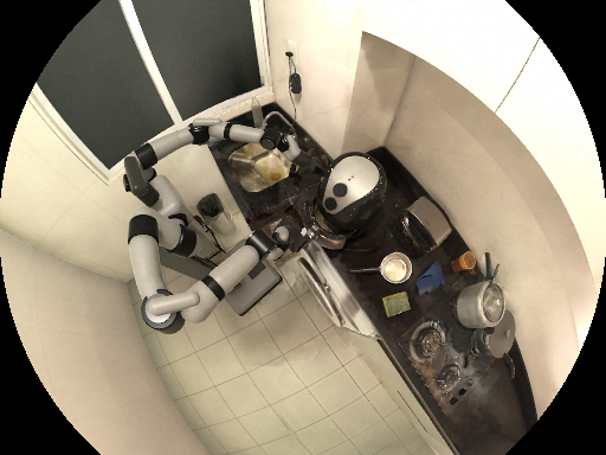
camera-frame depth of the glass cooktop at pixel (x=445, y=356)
663 millimeters

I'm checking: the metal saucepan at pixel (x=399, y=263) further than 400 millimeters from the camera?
Yes

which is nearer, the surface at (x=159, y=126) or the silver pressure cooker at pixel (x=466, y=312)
The silver pressure cooker at pixel (x=466, y=312)

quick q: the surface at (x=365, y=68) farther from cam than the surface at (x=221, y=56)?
No

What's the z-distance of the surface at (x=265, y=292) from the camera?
1582 millimeters

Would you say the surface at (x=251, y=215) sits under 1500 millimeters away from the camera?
Yes

